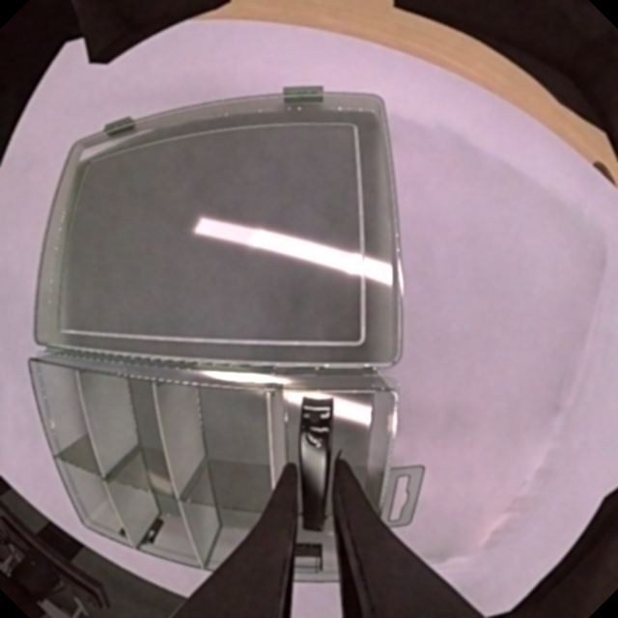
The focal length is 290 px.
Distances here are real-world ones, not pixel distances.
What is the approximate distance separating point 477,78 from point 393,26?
0.078m

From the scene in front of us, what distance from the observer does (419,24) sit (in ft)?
0.459

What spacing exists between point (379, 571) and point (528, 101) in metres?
0.297

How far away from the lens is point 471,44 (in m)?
0.140

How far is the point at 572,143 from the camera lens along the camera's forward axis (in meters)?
0.144

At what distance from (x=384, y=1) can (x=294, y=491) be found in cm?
33.1

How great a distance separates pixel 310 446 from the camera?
88 millimetres

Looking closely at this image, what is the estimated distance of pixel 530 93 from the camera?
0.141 meters

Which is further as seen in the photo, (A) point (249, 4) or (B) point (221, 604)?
(A) point (249, 4)

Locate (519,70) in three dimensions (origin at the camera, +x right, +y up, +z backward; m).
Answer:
(0.185, 0.209, -0.139)

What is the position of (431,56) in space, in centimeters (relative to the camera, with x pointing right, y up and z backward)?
(9.2, 19.1, -14.3)

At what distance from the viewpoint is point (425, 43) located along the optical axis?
142mm

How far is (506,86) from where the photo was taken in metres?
0.143

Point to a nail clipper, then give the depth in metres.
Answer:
(316, 477), 0.087 metres

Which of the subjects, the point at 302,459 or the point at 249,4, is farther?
the point at 249,4

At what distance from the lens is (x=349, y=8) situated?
0.140m

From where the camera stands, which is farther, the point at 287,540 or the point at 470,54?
the point at 470,54
